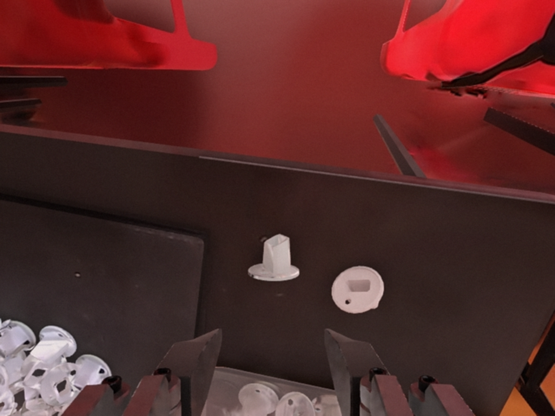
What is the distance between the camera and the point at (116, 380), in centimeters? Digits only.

9.6

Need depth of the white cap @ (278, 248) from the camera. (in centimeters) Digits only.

22.2

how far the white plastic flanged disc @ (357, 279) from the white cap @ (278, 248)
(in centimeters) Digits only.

5.7

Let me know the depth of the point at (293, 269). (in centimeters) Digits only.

23.2

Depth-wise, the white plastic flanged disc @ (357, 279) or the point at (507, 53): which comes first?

white plastic flanged disc @ (357, 279)

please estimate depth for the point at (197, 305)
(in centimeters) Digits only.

26.5

